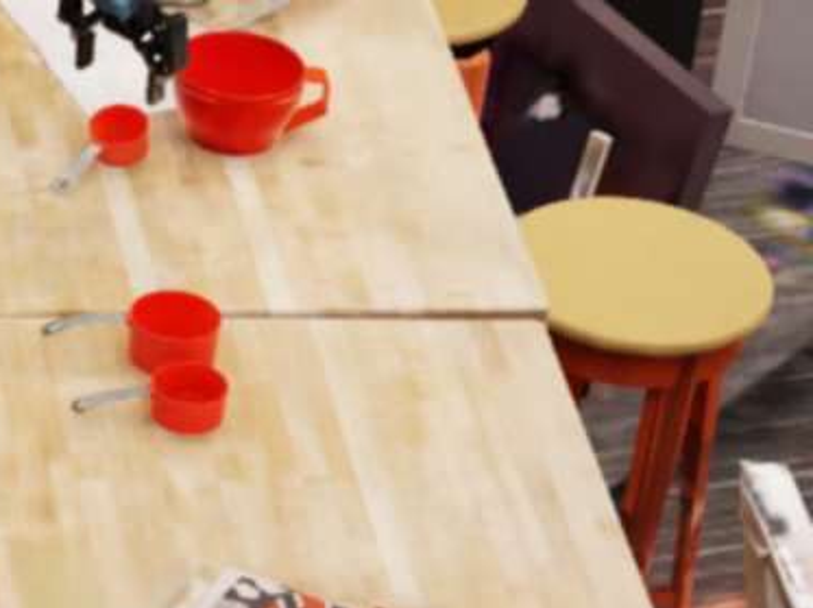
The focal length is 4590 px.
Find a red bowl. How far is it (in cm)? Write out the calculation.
Location: (238, 92)
Edge pixels: (172, 93), (328, 93)
Apparent size = 328 - 172 = 156 px
Physical size ≈ 16.9 cm
Depth = focal length * physical size / apparent size = 4590 * 16.9 / 156 = 497.2 cm
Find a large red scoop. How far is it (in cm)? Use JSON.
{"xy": [160, 336], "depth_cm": 441.7}
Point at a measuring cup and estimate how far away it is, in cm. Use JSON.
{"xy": [118, 127], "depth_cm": 470.8}
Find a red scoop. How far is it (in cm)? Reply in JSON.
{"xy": [175, 391], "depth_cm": 433.8}
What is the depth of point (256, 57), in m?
4.771
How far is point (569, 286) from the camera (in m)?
5.145
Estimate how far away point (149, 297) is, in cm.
439.6
